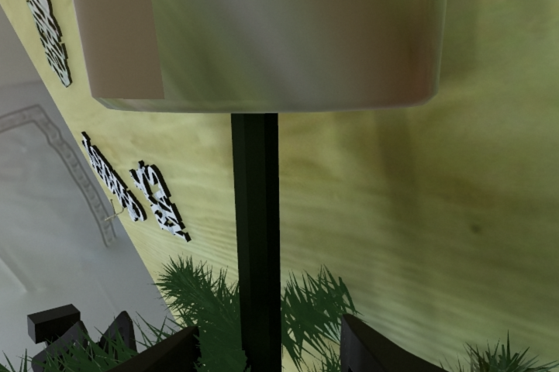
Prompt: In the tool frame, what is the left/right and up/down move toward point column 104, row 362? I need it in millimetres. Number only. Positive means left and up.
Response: (53, -15)

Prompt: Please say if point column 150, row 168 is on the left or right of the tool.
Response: left

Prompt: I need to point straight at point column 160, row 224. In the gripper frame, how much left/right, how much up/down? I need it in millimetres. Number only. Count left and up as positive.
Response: (119, -55)

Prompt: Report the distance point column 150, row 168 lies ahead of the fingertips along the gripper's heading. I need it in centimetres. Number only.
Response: 20

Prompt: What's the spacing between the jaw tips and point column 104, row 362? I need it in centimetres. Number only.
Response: 6

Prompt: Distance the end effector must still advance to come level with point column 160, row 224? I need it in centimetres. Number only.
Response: 25

